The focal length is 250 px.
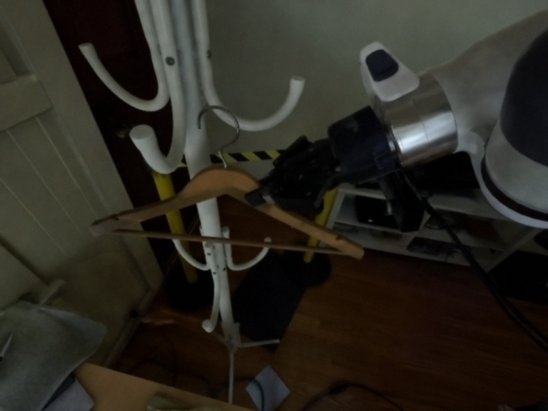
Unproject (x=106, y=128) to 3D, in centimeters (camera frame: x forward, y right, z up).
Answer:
(94.9, -64.7, 29.9)

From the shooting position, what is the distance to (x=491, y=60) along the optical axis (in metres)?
0.197

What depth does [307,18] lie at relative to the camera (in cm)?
132.2

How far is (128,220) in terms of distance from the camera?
0.365m

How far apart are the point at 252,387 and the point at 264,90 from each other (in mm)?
1729

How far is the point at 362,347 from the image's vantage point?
142.7 centimetres

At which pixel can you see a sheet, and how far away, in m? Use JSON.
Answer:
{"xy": [270, 386], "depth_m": 1.257}

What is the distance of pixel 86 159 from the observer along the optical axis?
0.857 m

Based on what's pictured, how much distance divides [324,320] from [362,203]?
0.838 metres

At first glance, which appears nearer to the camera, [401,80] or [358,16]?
[401,80]

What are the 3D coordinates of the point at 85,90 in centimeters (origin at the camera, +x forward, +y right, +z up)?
(84.0, -64.4, 39.4)

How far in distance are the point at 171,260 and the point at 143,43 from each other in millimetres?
1276

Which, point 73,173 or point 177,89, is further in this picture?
point 73,173

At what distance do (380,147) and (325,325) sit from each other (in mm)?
1504

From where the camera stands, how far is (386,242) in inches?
69.55

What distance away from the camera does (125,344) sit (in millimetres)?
1323

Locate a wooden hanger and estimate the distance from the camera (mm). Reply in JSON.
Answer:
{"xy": [239, 182], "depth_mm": 309}

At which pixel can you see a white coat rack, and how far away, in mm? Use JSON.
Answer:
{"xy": [174, 68], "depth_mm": 268}

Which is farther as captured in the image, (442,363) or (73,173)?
(442,363)

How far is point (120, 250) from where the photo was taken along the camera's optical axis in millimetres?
1159
